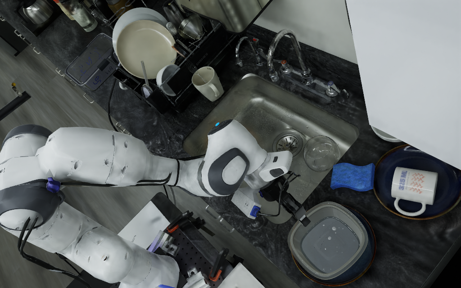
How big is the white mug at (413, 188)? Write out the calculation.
True size ~ 11.7 cm
Opposite edges: (409, 215), (416, 169)
Size in the image = sqrt((416 - 409)**2 + (215 - 169)**2) = 47 px
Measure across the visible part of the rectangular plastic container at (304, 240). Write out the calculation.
True size ~ 18.5 cm
Opposite edges: (302, 265), (353, 214)
Size in the image = sqrt((353 - 302)**2 + (265 - 214)**2) = 72 px
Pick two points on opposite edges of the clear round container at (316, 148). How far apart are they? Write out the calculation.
True size ~ 12.0 cm
Opposite edges: (308, 167), (332, 139)
Size in the image = sqrt((332 - 308)**2 + (167 - 139)**2) = 37 px
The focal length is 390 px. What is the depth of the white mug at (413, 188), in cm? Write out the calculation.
Distance from the camera = focal length * true size / size in the image = 390 * 11.7 / 47 = 97.1 cm
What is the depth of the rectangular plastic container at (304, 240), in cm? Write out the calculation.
Distance from the camera = focal length * true size / size in the image = 390 * 18.5 / 72 = 100.2 cm
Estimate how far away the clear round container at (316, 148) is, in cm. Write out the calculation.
Distance from the camera = focal length * true size / size in the image = 390 * 12.0 / 37 = 126.5 cm
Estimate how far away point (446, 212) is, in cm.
94.6
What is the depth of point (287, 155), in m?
0.92
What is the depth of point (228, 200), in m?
1.23
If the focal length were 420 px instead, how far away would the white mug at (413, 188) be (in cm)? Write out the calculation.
Distance from the camera = focal length * true size / size in the image = 420 * 11.7 / 47 = 104.6 cm
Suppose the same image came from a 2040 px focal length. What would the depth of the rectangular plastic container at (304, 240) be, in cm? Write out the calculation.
Distance from the camera = focal length * true size / size in the image = 2040 * 18.5 / 72 = 524.2 cm
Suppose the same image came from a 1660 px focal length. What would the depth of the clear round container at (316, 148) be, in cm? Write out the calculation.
Distance from the camera = focal length * true size / size in the image = 1660 * 12.0 / 37 = 538.4 cm
